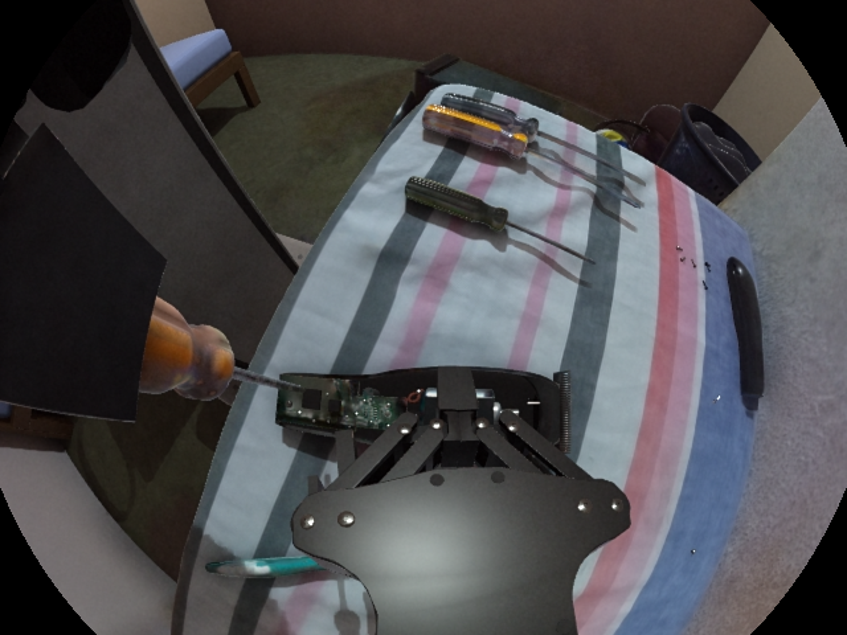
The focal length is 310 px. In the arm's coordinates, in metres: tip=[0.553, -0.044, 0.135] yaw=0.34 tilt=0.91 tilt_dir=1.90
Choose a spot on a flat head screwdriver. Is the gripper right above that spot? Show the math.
Flat head screwdriver: at (459, 102)
Going straight down, the gripper lands at: (445, 385)
Offset right in the picture ≈ 0.017 m
Offset up in the picture ≈ 0.211 m
Picture right, in the arm's axes = (cos(yaw), sin(yaw)) = (cos(0.34), sin(0.34)) = (0.943, 0.333)
Picture up, in the arm's axes = (-sin(yaw), cos(yaw)) = (-0.333, 0.943)
Move = offset right × picture right + offset up × picture up = 0.017 × (0.943, 0.333) + 0.211 × (-0.333, 0.943) = (-0.054, 0.205) m
Target = tip + move = (0.553, -0.044) + (-0.054, 0.205) = (0.499, 0.161) m
Distance to move = √((-0.054)² + 0.205²) = 0.212 m
Lined up (within 0.02 m)? 0.212 ≥ 0.02, so no
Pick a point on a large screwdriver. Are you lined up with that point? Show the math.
Large screwdriver: at (470, 132)
Going straight down, the gripper lands at: (445, 385)
Offset right in the picture ≈ 0.023 m
Offset up in the picture ≈ 0.176 m
Picture right, in the arm's axes = (cos(yaw), sin(yaw)) = (cos(0.34), sin(0.34)) = (0.943, 0.333)
Picture up, in the arm's axes = (-sin(yaw), cos(yaw)) = (-0.333, 0.943)
Move = offset right × picture right + offset up × picture up = 0.023 × (0.943, 0.333) + 0.176 × (-0.333, 0.943) = (-0.037, 0.174) m
Target = tip + move = (0.553, -0.044) + (-0.037, 0.174) = (0.516, 0.130) m
Distance to move = √((-0.037)² + 0.174²) = 0.178 m
Lined up (within 0.02 m)? 0.178 ≥ 0.02, so no
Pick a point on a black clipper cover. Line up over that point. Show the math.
Black clipper cover: at (739, 285)
Going straight down, the gripper lands at: (445, 385)
Offset right in the picture ≈ 0.266 m
Offset up in the picture ≈ 0.066 m
Picture right, in the arm's axes = (cos(yaw), sin(yaw)) = (cos(0.34), sin(0.34)) = (0.943, 0.333)
Picture up, in the arm's axes = (-sin(yaw), cos(yaw)) = (-0.333, 0.943)
Move = offset right × picture right + offset up × picture up = 0.266 × (0.943, 0.333) + 0.066 × (-0.333, 0.943) = (0.229, 0.151) m
Target = tip + move = (0.553, -0.044) + (0.229, 0.151) = (0.782, 0.107) m
Distance to move = √(0.229² + 0.151²) = 0.274 m
Already lined up (within 0.02 m)? 0.274 ≥ 0.02, so no
